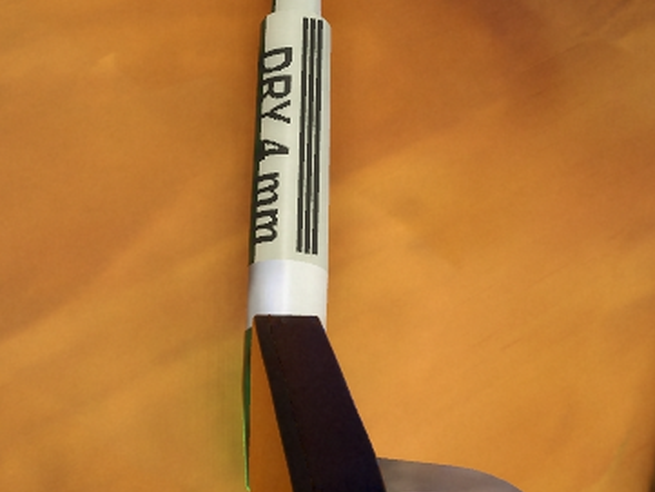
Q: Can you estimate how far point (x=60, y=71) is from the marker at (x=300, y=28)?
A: Going straight from the marker at (x=300, y=28) to point (x=60, y=71) covers 5.6 centimetres.
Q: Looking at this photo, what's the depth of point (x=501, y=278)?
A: Measured from the camera, point (x=501, y=278) is 23.8 centimetres away.
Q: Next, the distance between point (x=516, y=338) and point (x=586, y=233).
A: The segment joining point (x=516, y=338) and point (x=586, y=233) has a length of 3.5 centimetres.
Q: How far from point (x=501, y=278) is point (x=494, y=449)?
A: The distance of point (x=494, y=449) from point (x=501, y=278) is about 4.1 centimetres.
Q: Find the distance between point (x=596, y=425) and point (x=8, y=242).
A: From point (x=596, y=425) to point (x=8, y=242) it is 14.1 centimetres.
